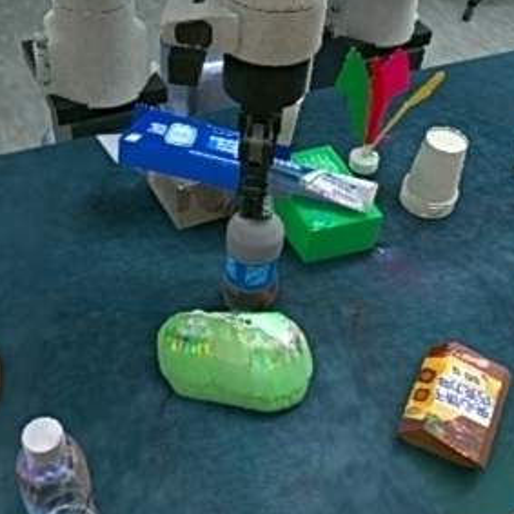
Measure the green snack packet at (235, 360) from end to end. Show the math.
Physical size ~ 15.7 cm
Opposite edges: (159, 360), (311, 360)
Size in pixels = 311 - 159 = 152 px
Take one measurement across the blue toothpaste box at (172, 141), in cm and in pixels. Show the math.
Physical size ~ 7.6 cm
Opposite edges: (164, 174), (179, 116)
Size in pixels = sqrt((179 - 164)**2 + (174 - 116)**2) = 60 px
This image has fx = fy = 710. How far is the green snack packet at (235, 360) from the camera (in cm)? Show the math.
Depth = focal length * physical size / size in pixels = 710 * 15.7 / 152 = 73.3 cm
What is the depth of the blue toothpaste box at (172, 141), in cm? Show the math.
Depth = focal length * physical size / size in pixels = 710 * 7.6 / 60 = 89.9 cm
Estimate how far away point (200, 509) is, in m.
0.647
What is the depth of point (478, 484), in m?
0.682
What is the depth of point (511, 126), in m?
1.107
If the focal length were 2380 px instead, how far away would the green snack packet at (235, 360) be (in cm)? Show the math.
Depth = focal length * physical size / size in pixels = 2380 * 15.7 / 152 = 245.8 cm
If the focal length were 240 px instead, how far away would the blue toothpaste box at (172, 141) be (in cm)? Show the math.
Depth = focal length * physical size / size in pixels = 240 * 7.6 / 60 = 30.4 cm
